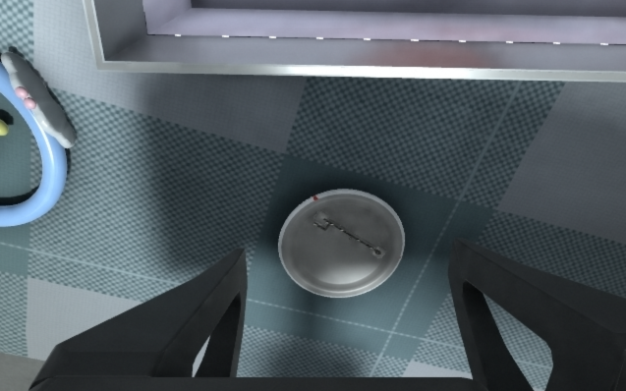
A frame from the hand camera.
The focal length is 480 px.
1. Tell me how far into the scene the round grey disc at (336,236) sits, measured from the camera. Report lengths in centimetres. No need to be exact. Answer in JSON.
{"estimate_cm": 16}
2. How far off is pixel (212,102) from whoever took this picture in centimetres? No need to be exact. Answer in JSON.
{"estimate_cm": 15}
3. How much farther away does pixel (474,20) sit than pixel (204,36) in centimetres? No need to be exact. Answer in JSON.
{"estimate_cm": 3}
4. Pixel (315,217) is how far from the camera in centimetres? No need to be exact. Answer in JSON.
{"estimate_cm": 16}
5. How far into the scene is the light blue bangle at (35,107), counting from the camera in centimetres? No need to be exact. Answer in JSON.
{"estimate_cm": 14}
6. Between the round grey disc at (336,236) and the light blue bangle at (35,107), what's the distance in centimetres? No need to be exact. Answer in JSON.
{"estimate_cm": 10}
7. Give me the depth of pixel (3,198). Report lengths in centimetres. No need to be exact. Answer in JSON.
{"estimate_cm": 16}
